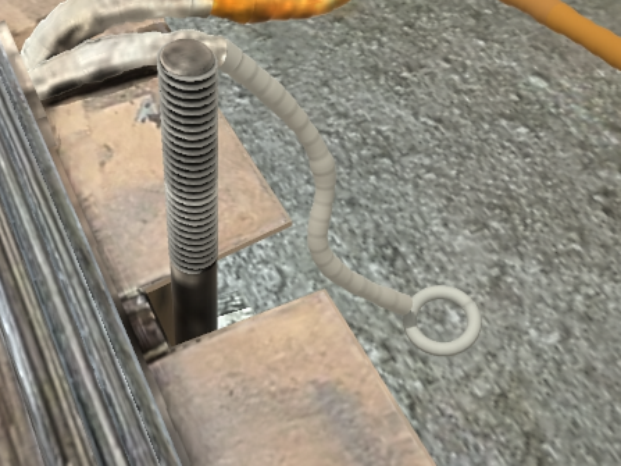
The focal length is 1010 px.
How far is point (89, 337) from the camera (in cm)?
19.8
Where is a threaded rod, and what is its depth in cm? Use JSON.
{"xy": [186, 95], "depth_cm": 19.5}
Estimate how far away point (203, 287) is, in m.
0.242
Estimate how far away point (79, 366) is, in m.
0.183
